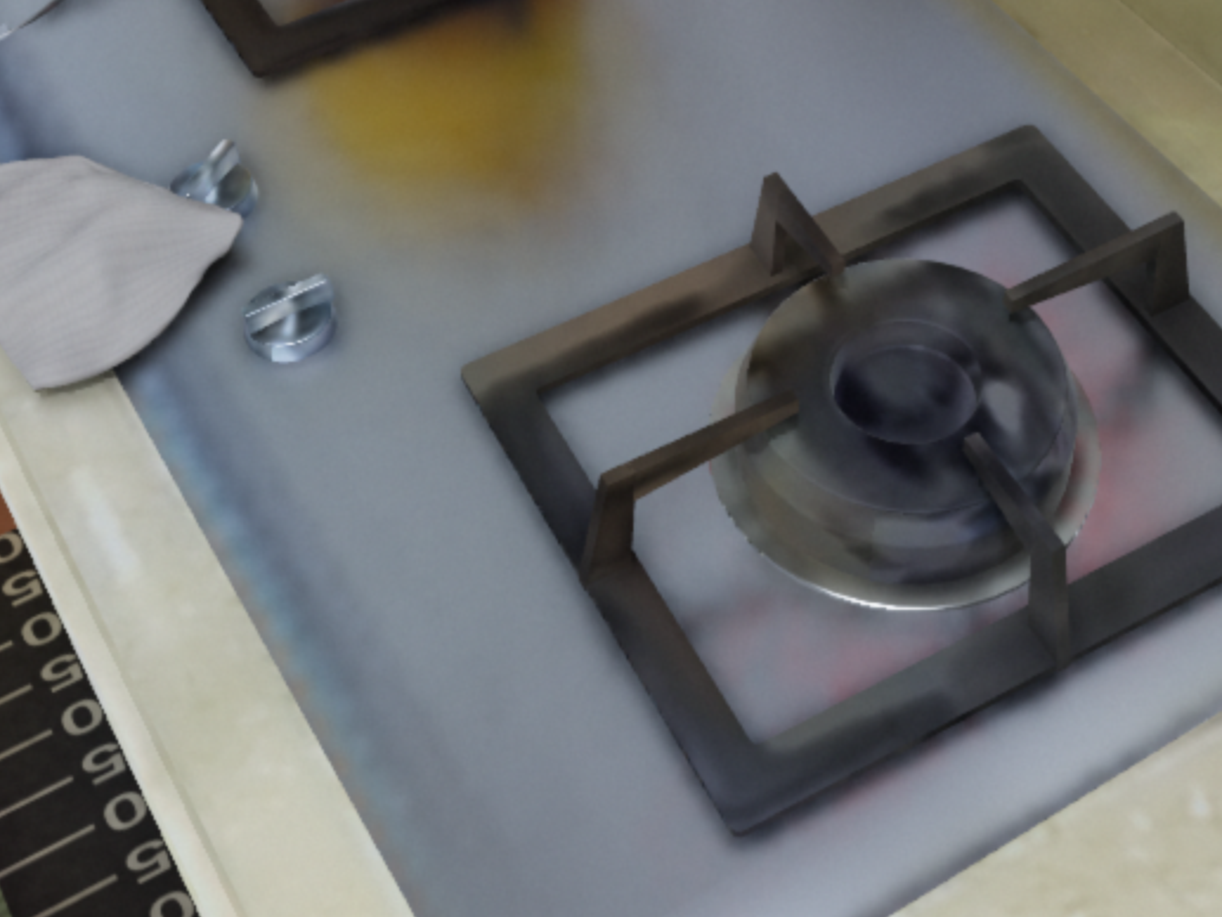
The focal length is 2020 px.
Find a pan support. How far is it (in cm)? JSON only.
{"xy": [707, 722], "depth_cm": 72.4}
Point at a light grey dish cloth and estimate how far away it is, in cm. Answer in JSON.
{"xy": [67, 265], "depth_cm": 86.2}
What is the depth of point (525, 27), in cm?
99.0
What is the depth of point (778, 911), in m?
0.683
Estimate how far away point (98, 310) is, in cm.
85.7
